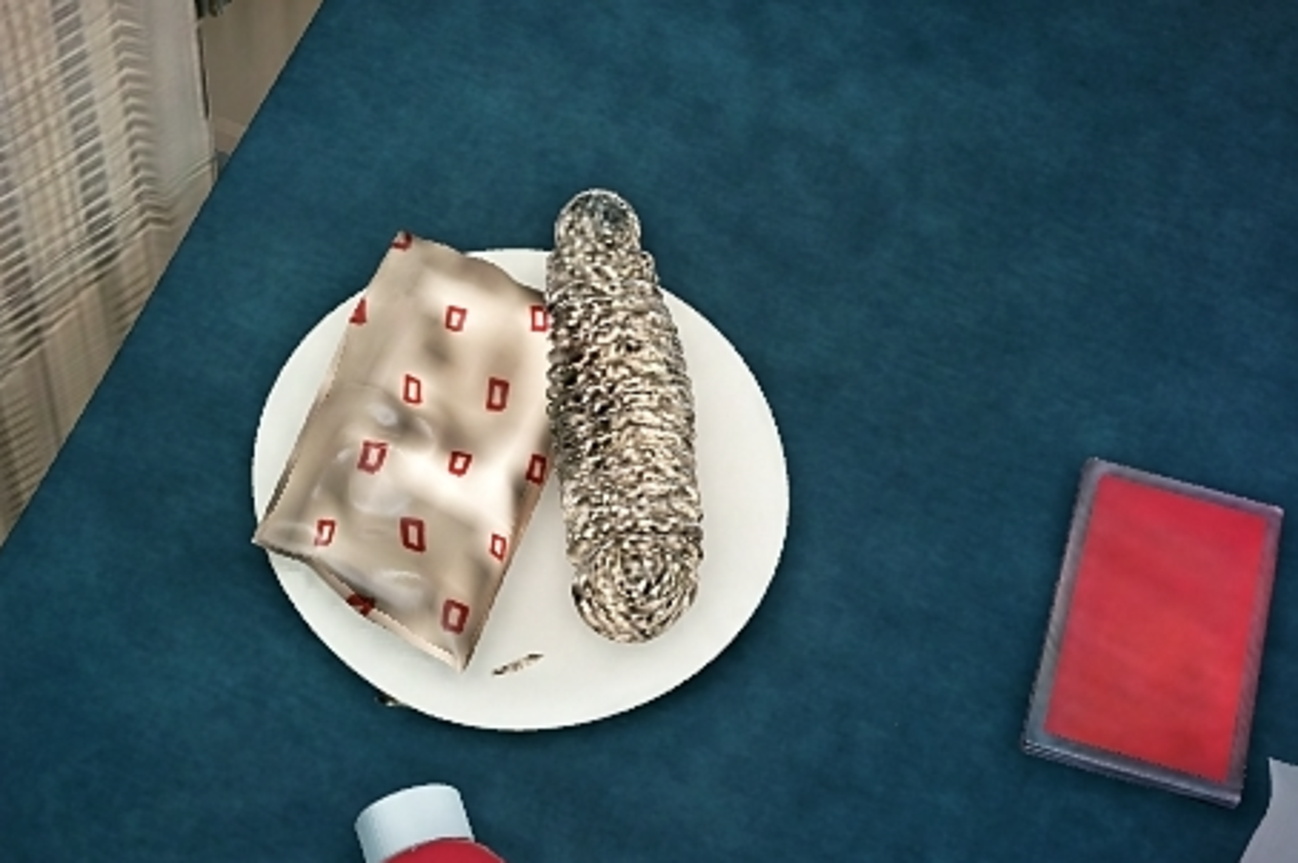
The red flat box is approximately 0.082 metres in width.
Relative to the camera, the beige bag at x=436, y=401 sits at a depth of 1.148 metres.
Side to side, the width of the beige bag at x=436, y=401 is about 0.093 metres.
